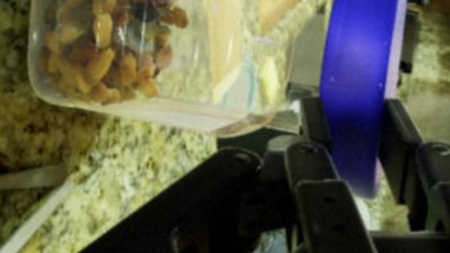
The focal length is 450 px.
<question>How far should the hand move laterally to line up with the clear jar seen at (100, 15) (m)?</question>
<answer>0.130 m to the left</answer>
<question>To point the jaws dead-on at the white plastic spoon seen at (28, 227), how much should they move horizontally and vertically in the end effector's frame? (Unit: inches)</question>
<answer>7.5 in to the left and 4.8 in down</answer>
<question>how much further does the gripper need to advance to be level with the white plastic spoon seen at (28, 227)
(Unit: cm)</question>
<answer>9.0 cm</answer>
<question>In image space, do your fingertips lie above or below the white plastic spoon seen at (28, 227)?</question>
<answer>above</answer>
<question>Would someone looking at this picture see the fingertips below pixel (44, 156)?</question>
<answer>no</answer>
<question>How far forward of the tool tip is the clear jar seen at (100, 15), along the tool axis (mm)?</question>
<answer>102 mm</answer>
